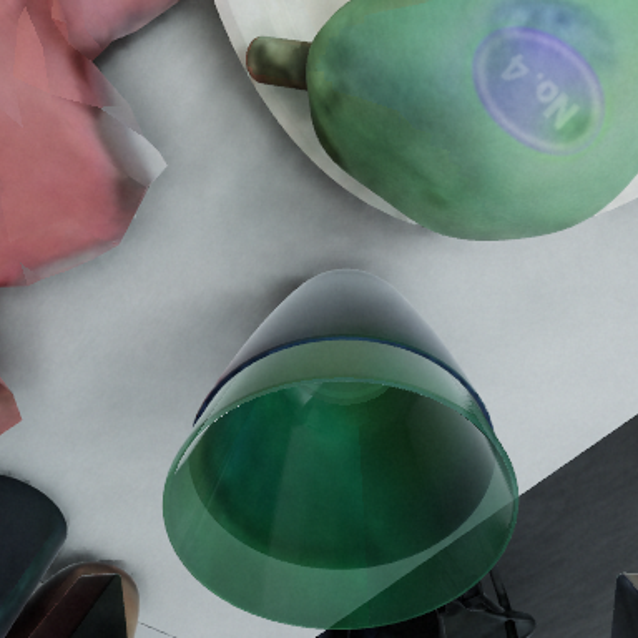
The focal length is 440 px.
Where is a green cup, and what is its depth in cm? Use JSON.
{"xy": [309, 462], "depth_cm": 15.3}
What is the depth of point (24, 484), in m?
0.219
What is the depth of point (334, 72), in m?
0.094
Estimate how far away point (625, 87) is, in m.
0.074
